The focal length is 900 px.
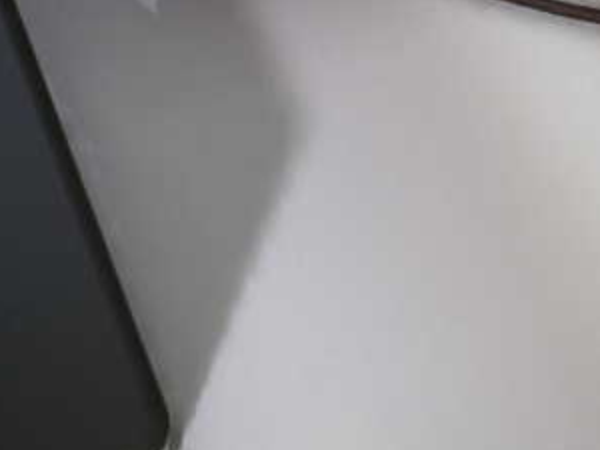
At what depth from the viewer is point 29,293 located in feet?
0.509

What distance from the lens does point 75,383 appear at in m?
0.150

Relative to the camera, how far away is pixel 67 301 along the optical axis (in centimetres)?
15.5

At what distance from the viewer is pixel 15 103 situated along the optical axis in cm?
16.8

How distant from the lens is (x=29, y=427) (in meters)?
0.147

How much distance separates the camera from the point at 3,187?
0.530 ft
